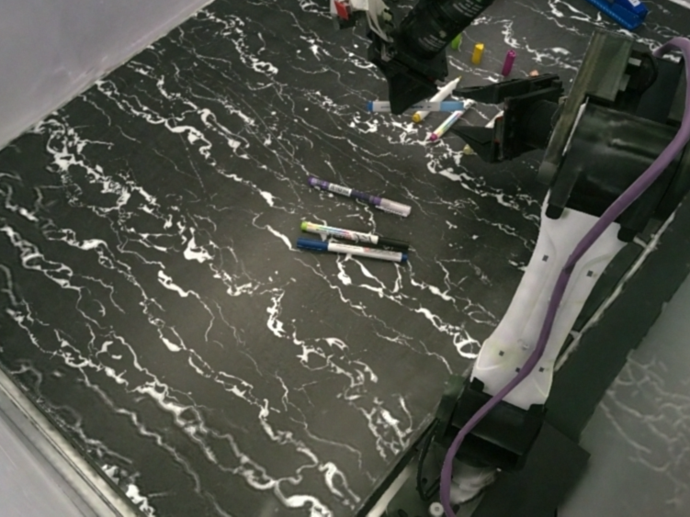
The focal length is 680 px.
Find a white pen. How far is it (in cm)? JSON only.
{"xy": [353, 235], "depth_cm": 87.6}
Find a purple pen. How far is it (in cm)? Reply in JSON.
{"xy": [335, 187], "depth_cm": 91.9}
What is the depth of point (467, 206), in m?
0.91
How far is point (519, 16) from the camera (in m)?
1.10
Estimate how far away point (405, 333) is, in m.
0.81
